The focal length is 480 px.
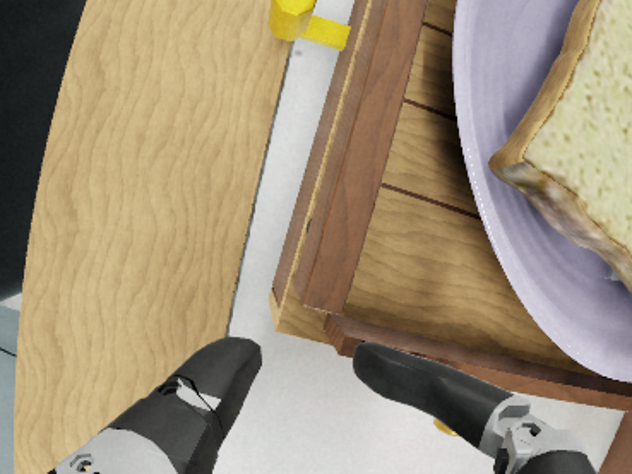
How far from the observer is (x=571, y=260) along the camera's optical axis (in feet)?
0.538

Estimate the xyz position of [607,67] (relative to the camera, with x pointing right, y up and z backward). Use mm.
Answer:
(97, 57, -133)

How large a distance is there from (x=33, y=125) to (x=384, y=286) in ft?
0.942

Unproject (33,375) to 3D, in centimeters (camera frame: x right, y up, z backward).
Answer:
(-13.4, -6.5, -19.4)

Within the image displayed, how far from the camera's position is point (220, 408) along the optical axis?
84 millimetres

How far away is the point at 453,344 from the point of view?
161 mm

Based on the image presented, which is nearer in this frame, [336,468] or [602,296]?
[602,296]

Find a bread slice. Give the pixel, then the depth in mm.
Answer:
[629, 106], 135 mm

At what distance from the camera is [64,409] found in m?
0.197

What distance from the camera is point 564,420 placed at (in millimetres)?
238

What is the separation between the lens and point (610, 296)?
0.165 metres

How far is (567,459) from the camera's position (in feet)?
0.214

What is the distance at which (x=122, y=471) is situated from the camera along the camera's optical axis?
64 millimetres

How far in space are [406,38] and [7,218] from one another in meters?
0.300

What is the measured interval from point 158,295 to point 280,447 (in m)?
0.093

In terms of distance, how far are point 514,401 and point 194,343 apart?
15.3 cm

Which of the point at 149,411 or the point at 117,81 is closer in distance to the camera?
the point at 149,411

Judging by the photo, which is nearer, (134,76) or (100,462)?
(100,462)
